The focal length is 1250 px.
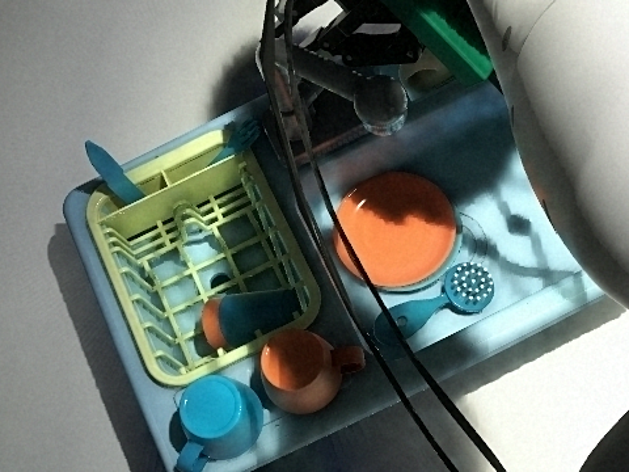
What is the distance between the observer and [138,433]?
1022 millimetres

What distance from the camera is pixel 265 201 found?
37.84 inches

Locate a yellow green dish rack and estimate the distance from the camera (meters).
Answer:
(174, 197), 0.996 meters

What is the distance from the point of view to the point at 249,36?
44.89 inches

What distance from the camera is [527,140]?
1.426 feet

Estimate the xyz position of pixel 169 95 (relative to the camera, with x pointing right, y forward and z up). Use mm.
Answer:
(-131, 1132, 127)

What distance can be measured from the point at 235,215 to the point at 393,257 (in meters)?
0.132

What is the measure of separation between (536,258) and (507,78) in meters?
0.518

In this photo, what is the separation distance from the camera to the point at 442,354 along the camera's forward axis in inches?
35.53

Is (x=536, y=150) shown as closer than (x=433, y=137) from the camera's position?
Yes

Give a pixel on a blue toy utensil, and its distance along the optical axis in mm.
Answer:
(463, 278), 956 mm

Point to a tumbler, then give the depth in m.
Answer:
[207,316], 0.959 m

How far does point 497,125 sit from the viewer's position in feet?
3.353

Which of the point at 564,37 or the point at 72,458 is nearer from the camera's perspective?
the point at 564,37

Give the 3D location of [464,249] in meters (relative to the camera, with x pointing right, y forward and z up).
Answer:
(0.119, 0.995, -0.011)

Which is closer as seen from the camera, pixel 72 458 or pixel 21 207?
pixel 72 458

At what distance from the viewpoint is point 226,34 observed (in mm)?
1145

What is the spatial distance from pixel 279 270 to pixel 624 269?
2.062 ft

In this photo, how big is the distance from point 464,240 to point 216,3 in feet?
1.126

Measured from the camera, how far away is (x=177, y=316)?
1.011m

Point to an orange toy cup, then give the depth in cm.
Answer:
(319,370), 86.7 cm

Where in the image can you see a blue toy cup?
[228, 425]
